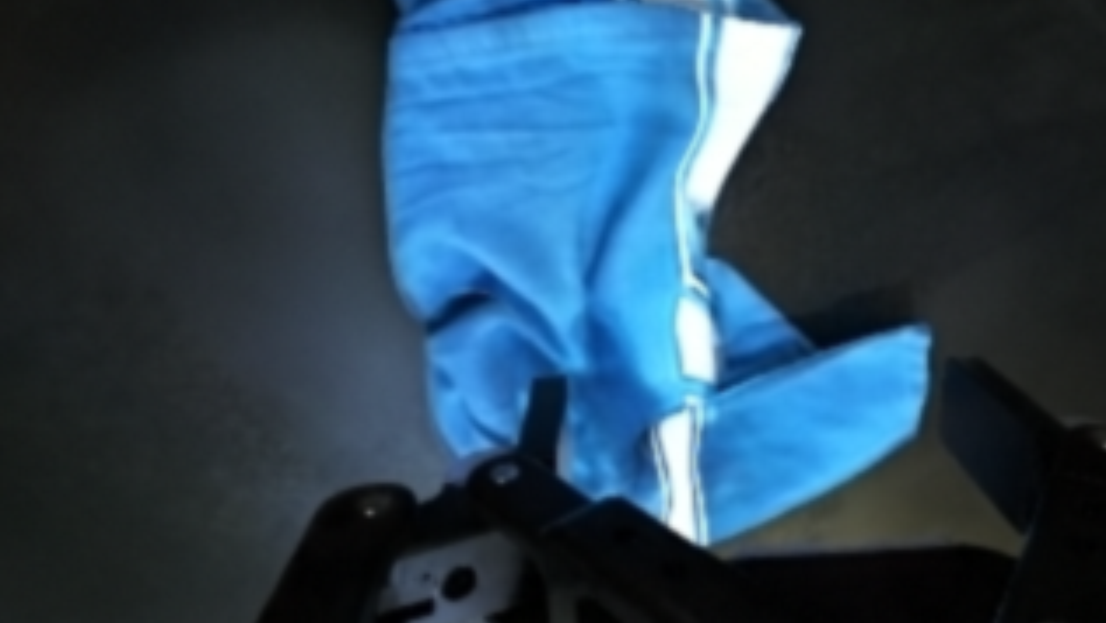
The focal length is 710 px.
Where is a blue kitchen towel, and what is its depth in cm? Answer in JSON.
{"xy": [617, 117], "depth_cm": 24.2}
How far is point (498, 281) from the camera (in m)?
0.250
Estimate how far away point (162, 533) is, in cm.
30.6
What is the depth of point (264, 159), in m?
0.254
